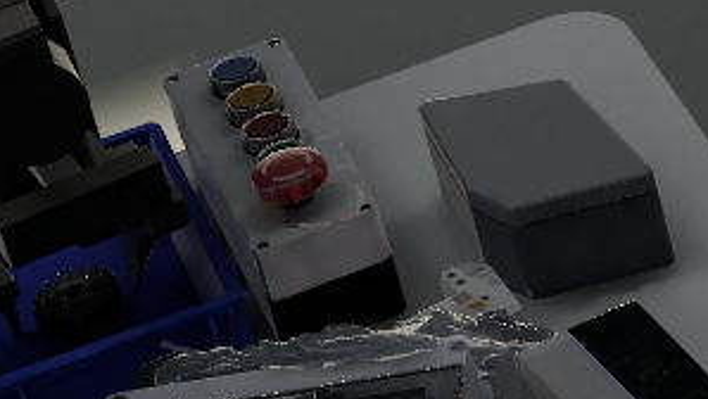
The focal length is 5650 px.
A straight line from the clear plastic bag at (343, 338) to the dark grey gear at (100, 300) would be 0.9 feet long.
The camera sees the dark grey gear at (100, 300) at a depth of 10.0 feet.
Looking at the spot at (514, 13) and the clear plastic bag at (343, 338), the one further back is the spot at (514, 13).
The picture puts the grey box at (538, 184) at a depth of 9.7 feet.
The camera sees the button box at (305, 212) at a depth of 9.8 feet.
The camera sees the spot at (72, 110) at a depth of 9.4 feet.
Comparing the spot at (312, 186) and the spot at (666, 43), the smaller distance from the camera belongs to the spot at (312, 186).
As the crow flies, the spot at (540, 309) to the grey box at (538, 184) is 0.2 feet.
